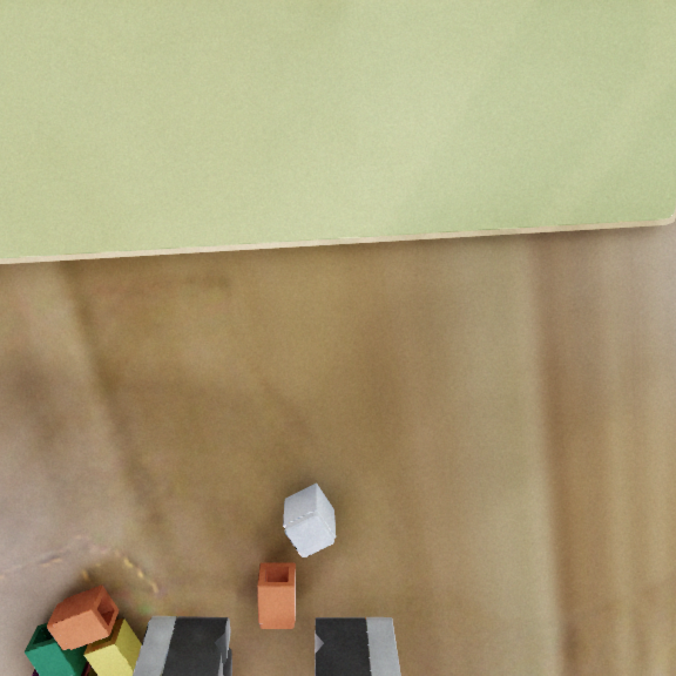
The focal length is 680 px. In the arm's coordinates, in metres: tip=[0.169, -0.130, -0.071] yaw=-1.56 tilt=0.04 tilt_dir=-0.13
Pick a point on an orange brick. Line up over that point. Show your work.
Orange brick: at (272, 599)
Spot straight below the gripper: (275, 605)
Gap right in the picture ~ -0.001 m
Gap up in the picture ~ 0.002 m
Picture right, in the arm's axes = (cos(yaw), sin(yaw)) = (cos(-1.56), sin(-1.56)) = (0.011, -1.000)
Picture up, in the arm's axes = (-sin(yaw), cos(yaw)) = (1.000, 0.011)
Move = gap right * picture right + gap up * picture up = -0.001 * (0.011, -1.000) + 0.002 * (1.000, 0.011) = (0.002, 0.001) m
Goal = tip + move = (0.169, -0.130) + (0.002, 0.001) = (0.171, -0.129) m
Length of the move = sqrt(0.002**2 + 0.001**2) = 0.002 m
Lined up before moving (within 0.02 m)? 0.002 < 0.02, so yes
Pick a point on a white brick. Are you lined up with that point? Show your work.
White brick: at (303, 521)
Spot straight below the gripper: (275, 605)
Gap right in the picture ~ 0.006 m
Gap up in the picture ~ 0.023 m
Picture right, in the arm's axes = (cos(yaw), sin(yaw)) = (cos(-1.56), sin(-1.56)) = (0.011, -1.000)
Picture up, in the arm's axes = (-sin(yaw), cos(yaw)) = (1.000, 0.011)
Move = gap right * picture right + gap up * picture up = 0.006 * (0.011, -1.000) + 0.023 * (1.000, 0.011) = (0.023, -0.006) m
Goal = tip + move = (0.169, -0.130) + (0.023, -0.006) = (0.192, -0.136) m
Length of the move = sqrt(0.023**2 + (-0.006)**2) = 0.024 m
Lined up (within 0.02 m)? 0.024 >= 0.02, so no
